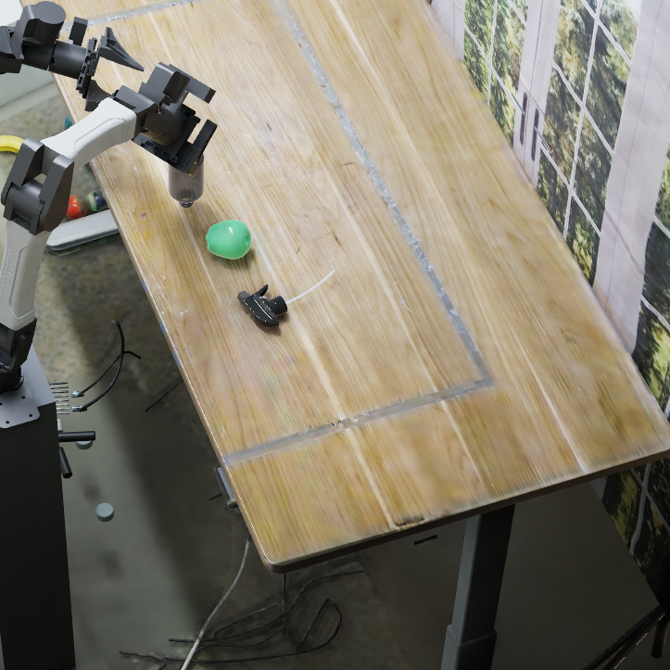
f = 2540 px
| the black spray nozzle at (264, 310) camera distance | 4.4 m |
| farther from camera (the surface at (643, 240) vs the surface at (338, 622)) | the surface at (338, 622) |
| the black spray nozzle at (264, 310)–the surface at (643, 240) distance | 0.7 m |
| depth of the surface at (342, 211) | 4.6 m |
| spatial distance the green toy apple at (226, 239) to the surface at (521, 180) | 0.6 m |
